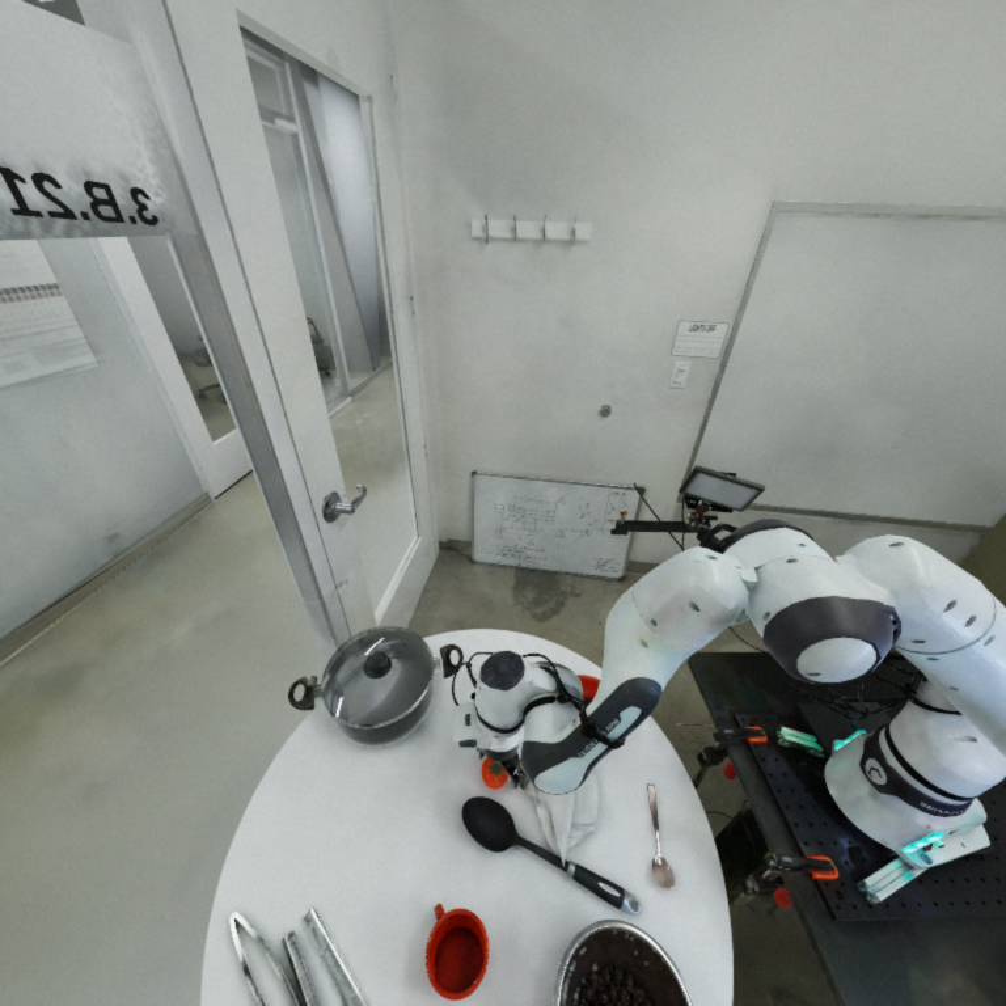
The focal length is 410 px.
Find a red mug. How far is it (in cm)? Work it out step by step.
Location: (444, 951)
Edge pixels: (427, 948), (488, 959)
Apparent span = sqrt((488 - 427)^2 + (959 - 948)^2) = 62 px
Real span: about 9.1 cm
Distance = focal length * real span / apparent span = 410 * 9.1 / 62 = 60.2 cm
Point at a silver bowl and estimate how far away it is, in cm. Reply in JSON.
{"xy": [658, 972], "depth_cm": 60.3}
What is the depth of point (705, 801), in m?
1.453
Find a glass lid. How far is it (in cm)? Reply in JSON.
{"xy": [392, 656], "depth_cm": 93.3}
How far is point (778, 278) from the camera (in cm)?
148.8
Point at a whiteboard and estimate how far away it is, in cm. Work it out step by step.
Location: (520, 524)
Edge pixels: (471, 518), (635, 534)
Apparent span = sqrt((635 - 471)^2 + (534 - 518)^2) = 165 px
Real span: about 89.8 cm
Distance = focal length * real span / apparent span = 410 * 89.8 / 165 = 223.1 cm
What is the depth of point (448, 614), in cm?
210.7
